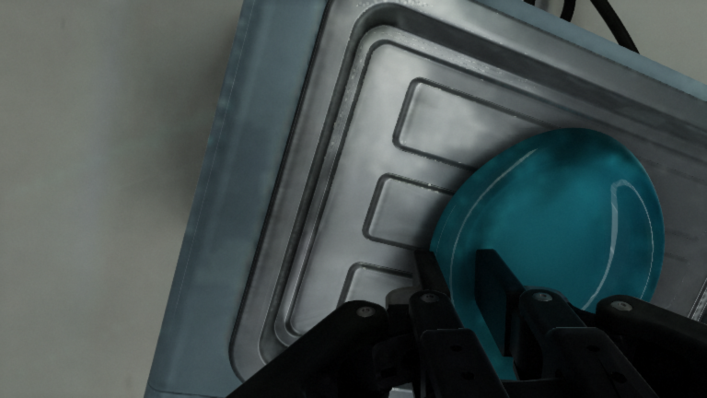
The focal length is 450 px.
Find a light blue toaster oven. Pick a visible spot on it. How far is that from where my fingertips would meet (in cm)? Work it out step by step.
Where the fingertips would meet: pixel (452, 273), depth ≈ 17.0 cm
Light blue toaster oven: pixel (232, 141), depth ≈ 14.0 cm
Forward = object depth - fingertip depth = 14.0 - 17.0 = -3.0 cm
Right of the fingertips ≈ -7.5 cm
Down from the fingertips ≈ -4.6 cm
Distance = √(forward² + right² + down²) = √((-3.0)² + (-7.5)² + (-4.6)²) = 9.3 cm
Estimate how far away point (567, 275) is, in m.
0.185
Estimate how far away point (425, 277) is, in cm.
14.3
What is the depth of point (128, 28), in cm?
30.3
